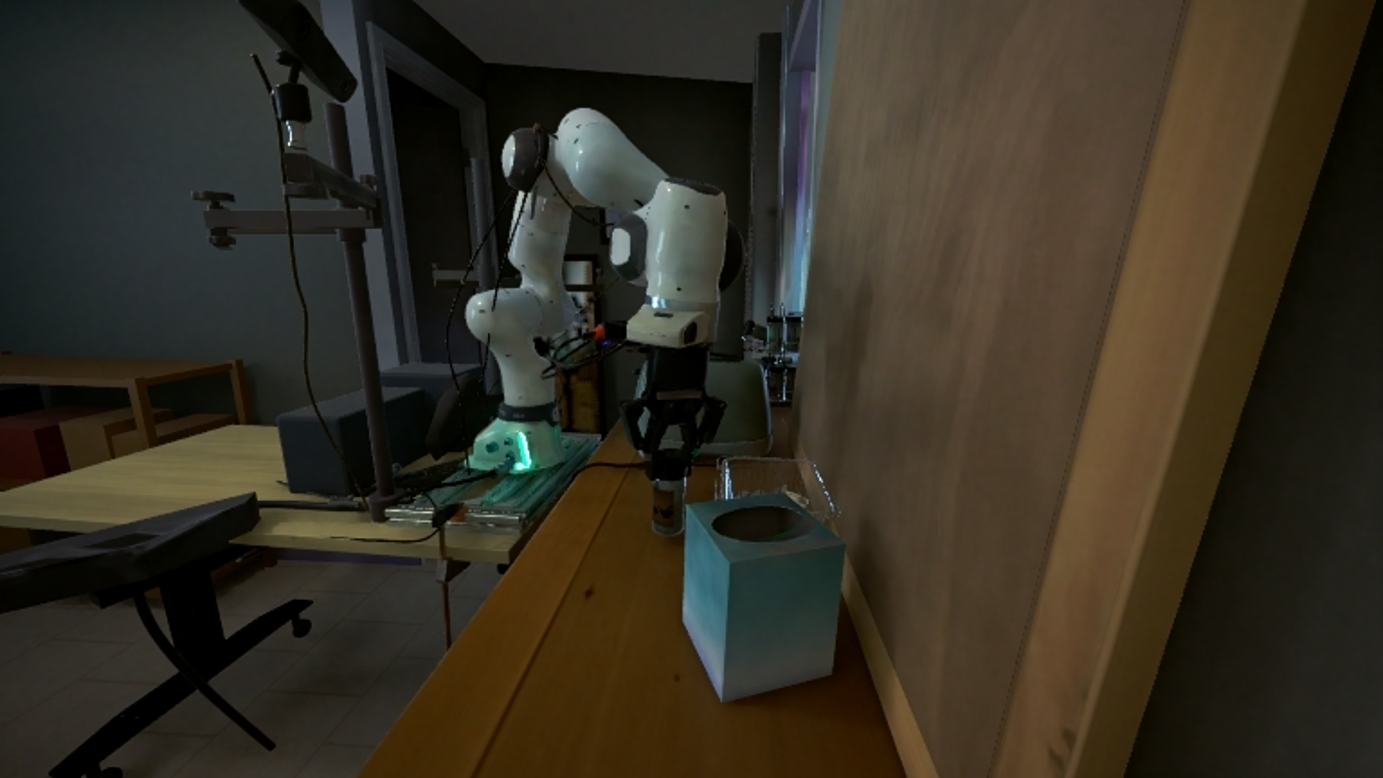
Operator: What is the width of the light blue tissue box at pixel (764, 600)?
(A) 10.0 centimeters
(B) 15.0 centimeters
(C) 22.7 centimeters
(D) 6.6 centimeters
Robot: B
